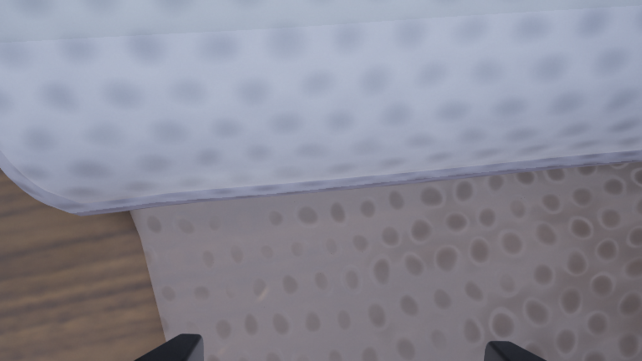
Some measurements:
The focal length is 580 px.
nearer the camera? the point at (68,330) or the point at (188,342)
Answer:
Of the two, the point at (68,330) and the point at (188,342), the one nearest the camera is the point at (188,342).
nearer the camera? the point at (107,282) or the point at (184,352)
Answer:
Of the two, the point at (107,282) and the point at (184,352), the one nearest the camera is the point at (184,352).
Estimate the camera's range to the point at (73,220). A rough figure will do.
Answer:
From the viewpoint of this photo, the point at (73,220) is 0.17 m away.
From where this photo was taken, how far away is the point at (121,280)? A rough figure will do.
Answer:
The depth of the point at (121,280) is 0.17 m.
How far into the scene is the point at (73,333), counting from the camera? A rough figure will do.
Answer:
In this image, the depth of the point at (73,333) is roughly 0.16 m.
